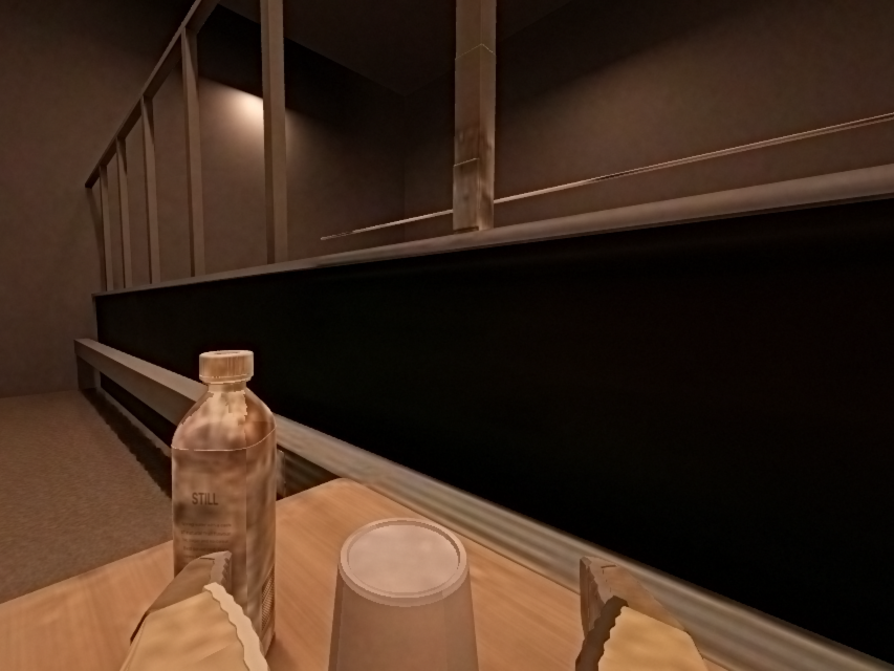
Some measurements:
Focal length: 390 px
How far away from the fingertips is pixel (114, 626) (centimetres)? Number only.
29.7

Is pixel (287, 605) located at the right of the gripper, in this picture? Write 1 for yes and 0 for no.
0

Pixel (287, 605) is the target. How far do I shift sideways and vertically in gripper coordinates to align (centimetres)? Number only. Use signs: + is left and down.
9.1, 12.6

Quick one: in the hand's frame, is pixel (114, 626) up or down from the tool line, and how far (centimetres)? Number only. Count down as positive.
12.9

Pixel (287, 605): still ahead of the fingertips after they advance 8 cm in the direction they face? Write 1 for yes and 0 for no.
1

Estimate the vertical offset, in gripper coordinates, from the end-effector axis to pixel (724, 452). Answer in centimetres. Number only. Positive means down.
2.3

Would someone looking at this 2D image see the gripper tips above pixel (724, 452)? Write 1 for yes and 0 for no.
0

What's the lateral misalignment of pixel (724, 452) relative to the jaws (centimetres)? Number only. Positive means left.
-34.4

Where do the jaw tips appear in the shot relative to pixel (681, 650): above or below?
above

